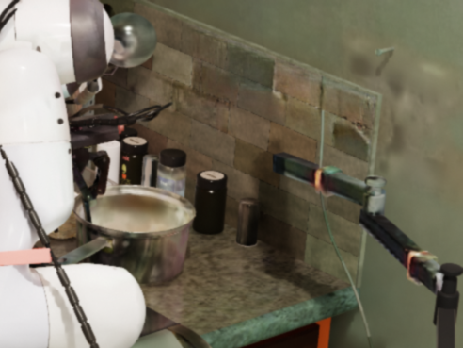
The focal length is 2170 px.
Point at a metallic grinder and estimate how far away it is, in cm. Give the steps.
Pixel: (251, 218)
Edge pixels: (246, 247), (249, 198)
Span in pixels = √((249 - 246)² + (247 - 198)²) = 49 px
Real span ≈ 7.4 cm
Depth = focal length × real span / span in pixels = 2170 × 7.4 / 49 = 327.7 cm
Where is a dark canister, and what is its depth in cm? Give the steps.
Pixel: (215, 193)
Edge pixels: (207, 234), (212, 170)
Span in pixels = √((212 - 207)² + (234 - 170)²) = 64 px
Real span ≈ 9.7 cm
Depth = focal length × real span / span in pixels = 2170 × 9.7 / 64 = 328.9 cm
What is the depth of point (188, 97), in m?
3.349
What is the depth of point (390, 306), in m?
3.126
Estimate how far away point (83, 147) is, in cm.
300.6
